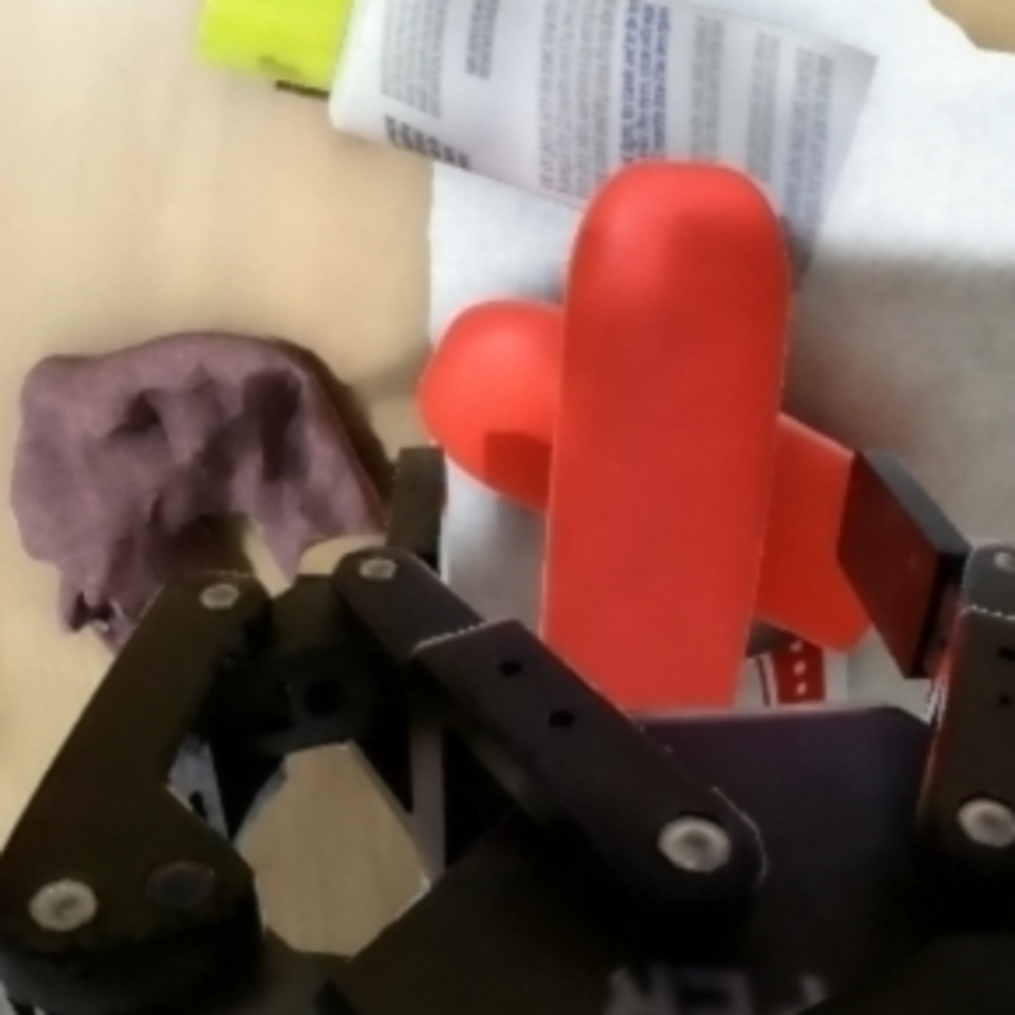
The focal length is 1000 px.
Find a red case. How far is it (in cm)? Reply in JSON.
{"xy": [705, 411], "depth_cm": 16.7}
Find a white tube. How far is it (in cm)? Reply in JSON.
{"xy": [418, 61], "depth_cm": 15.1}
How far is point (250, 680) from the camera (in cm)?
11.2
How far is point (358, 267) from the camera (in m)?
0.199
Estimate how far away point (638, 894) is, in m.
0.070
